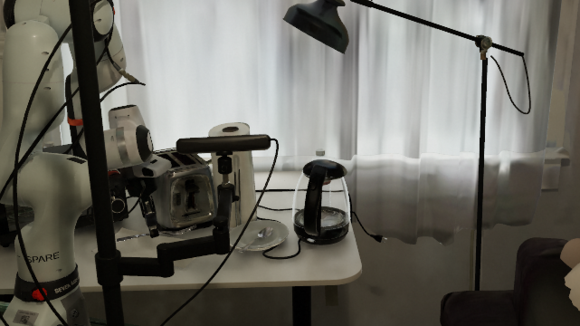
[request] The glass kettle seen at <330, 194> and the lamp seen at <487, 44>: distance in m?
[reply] around 0.77 m
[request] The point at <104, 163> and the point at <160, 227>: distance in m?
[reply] around 0.94 m
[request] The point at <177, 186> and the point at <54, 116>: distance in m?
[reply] around 0.70 m
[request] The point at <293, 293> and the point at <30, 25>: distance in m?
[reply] around 1.18 m
